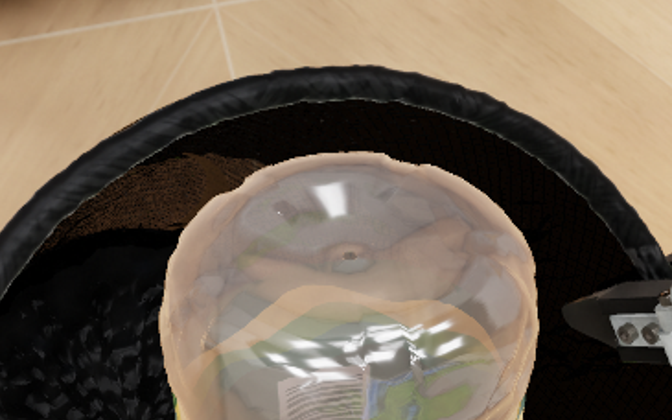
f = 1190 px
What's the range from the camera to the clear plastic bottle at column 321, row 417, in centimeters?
Approximately 15.0 centimeters.
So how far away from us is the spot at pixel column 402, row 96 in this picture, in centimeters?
I'd estimate 30.9 centimeters.
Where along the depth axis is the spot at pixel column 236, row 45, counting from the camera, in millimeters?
712 millimeters or so.
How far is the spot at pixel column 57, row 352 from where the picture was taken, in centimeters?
Close to 52.1 centimeters.
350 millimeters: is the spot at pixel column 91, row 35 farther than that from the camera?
Yes.
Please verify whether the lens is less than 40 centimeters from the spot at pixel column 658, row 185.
No.
